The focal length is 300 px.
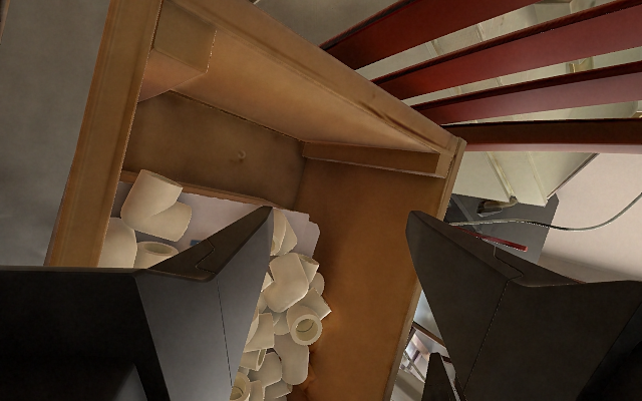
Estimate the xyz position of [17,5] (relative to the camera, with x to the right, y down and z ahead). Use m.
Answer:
(-0.566, -0.364, 0.553)

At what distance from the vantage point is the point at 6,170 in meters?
0.582

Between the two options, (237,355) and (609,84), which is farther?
(609,84)

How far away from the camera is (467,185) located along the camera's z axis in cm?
68.7

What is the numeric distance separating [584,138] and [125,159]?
0.476 meters

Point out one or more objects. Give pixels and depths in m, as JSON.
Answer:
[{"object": "white pipe fitting", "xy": [154, 196], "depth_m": 0.230}, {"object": "pipe elbow", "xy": [276, 293], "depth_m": 0.307}, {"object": "reddish brown wooden chair", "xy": [601, 84], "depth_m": 0.205}]

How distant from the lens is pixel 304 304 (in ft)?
1.061

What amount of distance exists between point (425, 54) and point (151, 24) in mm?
370

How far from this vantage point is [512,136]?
12.90 inches

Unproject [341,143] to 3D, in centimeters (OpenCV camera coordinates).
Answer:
(2.9, -8.0, 41.8)

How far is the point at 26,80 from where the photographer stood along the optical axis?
57.7 cm

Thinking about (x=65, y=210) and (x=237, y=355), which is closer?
(x=237, y=355)

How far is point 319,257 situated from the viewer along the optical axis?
1.398 ft

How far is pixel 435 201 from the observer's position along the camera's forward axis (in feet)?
1.028

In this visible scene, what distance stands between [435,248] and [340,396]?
35.0cm

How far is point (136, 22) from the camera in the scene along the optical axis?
128mm

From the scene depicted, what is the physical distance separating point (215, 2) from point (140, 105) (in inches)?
9.84

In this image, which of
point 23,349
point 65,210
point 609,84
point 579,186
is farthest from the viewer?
point 579,186
